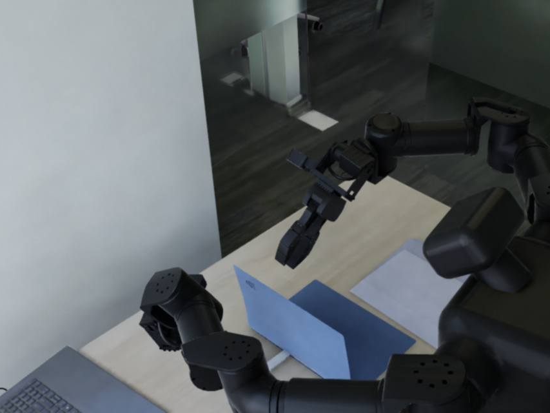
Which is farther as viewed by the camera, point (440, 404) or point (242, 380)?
point (242, 380)

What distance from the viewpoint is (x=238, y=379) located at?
3.895 feet

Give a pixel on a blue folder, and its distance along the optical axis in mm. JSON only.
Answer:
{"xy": [354, 353], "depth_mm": 1781}

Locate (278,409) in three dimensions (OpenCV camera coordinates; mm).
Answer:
(6, 297, 1153)

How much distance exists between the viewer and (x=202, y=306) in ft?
4.546

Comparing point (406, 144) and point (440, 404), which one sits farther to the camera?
point (406, 144)

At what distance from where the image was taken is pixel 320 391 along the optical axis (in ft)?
3.742

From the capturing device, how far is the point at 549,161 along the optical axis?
1.509 metres

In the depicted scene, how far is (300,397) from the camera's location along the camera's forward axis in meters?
1.143

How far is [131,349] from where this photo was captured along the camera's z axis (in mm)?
1816

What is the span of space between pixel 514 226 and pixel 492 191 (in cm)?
6.1

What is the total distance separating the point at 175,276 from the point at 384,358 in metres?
0.596

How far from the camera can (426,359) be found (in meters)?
1.102

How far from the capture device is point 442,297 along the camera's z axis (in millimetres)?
1904

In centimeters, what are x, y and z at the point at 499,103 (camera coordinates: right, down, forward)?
(46.6, -21.3, 164.8)

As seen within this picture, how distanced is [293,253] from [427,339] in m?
0.386

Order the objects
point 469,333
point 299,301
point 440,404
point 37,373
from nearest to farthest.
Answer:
point 440,404 → point 469,333 → point 37,373 → point 299,301

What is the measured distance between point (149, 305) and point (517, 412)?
2.119 feet

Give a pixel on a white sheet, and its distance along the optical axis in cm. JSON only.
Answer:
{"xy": [412, 246], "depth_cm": 206.0}
